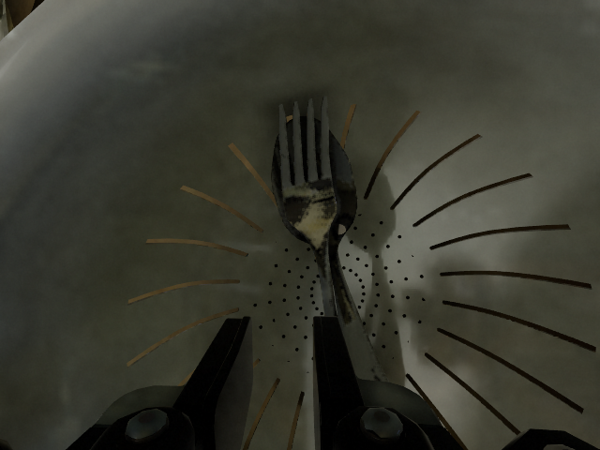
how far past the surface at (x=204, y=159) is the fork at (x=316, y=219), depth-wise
2.2 cm.
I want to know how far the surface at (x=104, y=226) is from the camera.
10.3 cm.
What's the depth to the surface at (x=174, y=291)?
16.8 cm.
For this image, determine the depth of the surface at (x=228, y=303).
20.0 cm.
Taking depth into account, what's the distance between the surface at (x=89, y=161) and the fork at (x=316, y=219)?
9.6 cm.
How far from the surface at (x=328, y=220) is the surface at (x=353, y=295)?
9.0 cm.
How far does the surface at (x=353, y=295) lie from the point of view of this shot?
22.0 cm.
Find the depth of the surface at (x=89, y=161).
8.3 cm.
